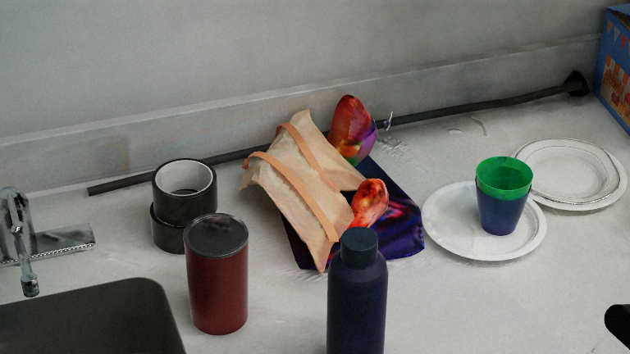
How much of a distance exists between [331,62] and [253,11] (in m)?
0.167

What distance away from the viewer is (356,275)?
1463 mm

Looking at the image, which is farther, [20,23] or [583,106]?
[583,106]

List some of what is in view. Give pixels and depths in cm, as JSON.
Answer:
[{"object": "white plate", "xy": [462, 218], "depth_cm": 182.5}, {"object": "plastic plate", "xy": [584, 179], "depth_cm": 189.6}, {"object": "beige bag", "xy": [323, 214], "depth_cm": 175.3}, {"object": "green cup", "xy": [509, 183], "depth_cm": 180.4}, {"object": "dark blue water bottle", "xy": [369, 288], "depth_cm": 146.8}, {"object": "tape roll", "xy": [170, 182], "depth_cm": 177.7}]

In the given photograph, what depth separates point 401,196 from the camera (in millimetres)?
1830

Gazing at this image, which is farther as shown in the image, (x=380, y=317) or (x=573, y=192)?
(x=573, y=192)

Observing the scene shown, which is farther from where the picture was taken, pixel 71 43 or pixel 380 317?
pixel 71 43

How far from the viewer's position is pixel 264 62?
73.61 inches

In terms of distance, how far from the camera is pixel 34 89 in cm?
177.2

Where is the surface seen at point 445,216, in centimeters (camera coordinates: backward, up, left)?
(-182.7, -5.8, -19.2)

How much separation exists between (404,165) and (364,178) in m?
0.104

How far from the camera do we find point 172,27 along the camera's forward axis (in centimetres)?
178.1

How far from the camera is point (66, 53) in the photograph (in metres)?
1.753

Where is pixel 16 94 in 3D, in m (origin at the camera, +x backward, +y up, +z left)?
(-1.768, 0.117, 0.424)

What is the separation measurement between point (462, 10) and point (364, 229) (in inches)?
22.83

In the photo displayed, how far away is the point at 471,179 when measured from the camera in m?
1.899

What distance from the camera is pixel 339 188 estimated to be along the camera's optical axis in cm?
180.8

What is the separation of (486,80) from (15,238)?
0.787 m
